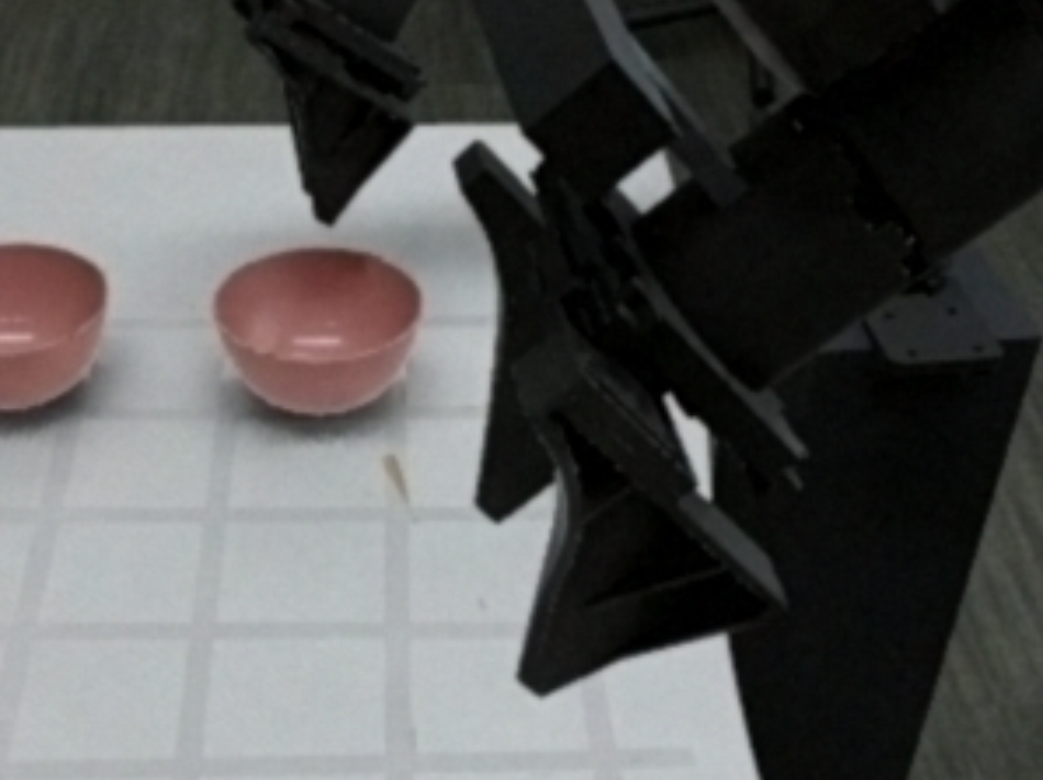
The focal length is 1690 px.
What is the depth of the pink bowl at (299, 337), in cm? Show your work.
Actual size ~ 10.8 cm
Opposite edges: (217, 330), (420, 330)
Size in pixels = 420 - 217 = 203 px
Depth = focal length * actual size / size in pixels = 1690 * 10.8 / 203 = 89.9 cm
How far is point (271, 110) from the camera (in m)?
2.769
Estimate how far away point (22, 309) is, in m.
0.991
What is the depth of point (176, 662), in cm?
80.0
